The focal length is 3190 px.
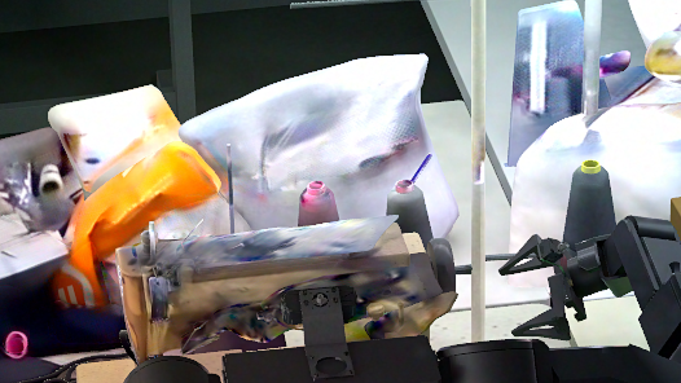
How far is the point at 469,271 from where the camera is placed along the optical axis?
485.6cm

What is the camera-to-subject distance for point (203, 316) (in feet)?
14.609

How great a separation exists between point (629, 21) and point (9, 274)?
1.469 m

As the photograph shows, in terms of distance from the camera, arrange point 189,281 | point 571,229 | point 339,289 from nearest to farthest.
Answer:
1. point 339,289
2. point 189,281
3. point 571,229

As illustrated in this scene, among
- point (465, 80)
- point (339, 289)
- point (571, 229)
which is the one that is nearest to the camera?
point (339, 289)

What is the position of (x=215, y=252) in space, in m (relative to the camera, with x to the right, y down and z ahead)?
(-0.174, 0.086, 4.450)

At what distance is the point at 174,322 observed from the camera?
445.1 centimetres

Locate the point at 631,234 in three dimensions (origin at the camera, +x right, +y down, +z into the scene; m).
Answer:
(0.396, 0.059, 4.352)

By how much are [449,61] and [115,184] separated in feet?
3.371

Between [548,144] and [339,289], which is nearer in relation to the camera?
[339,289]

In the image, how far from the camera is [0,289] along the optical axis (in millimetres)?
4942

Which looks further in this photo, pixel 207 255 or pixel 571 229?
pixel 571 229

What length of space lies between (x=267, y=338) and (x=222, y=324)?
0.067 metres

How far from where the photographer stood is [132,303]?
4.441m

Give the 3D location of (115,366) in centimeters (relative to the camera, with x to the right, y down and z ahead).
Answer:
(-32.9, 25.7, 466.8)

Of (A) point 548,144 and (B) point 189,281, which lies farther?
(A) point 548,144

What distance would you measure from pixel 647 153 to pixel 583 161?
10.3cm

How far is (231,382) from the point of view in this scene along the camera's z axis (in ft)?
12.857

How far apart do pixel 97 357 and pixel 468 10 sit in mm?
1355

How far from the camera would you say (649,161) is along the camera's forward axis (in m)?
5.003

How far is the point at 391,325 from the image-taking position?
4463mm

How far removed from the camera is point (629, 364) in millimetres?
4095

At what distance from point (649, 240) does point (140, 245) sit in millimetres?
715
